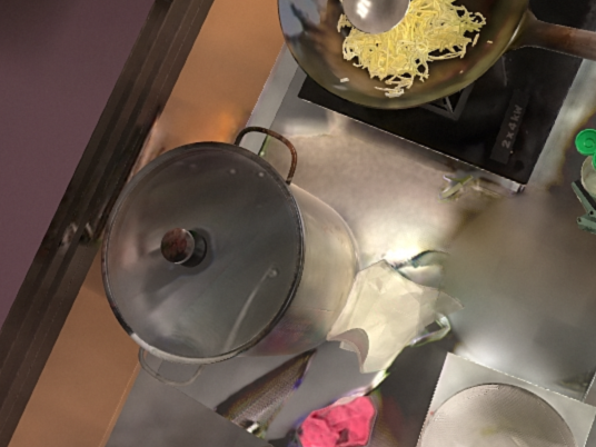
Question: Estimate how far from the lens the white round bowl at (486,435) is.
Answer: 119 cm.

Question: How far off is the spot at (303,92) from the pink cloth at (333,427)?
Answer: 57 cm.

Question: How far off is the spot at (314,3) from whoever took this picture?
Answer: 120 cm.

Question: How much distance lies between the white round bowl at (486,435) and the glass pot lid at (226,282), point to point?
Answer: 49 cm.

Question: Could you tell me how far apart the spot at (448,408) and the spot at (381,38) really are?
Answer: 59 cm.

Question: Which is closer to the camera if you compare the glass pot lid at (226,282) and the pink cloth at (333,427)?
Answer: The glass pot lid.

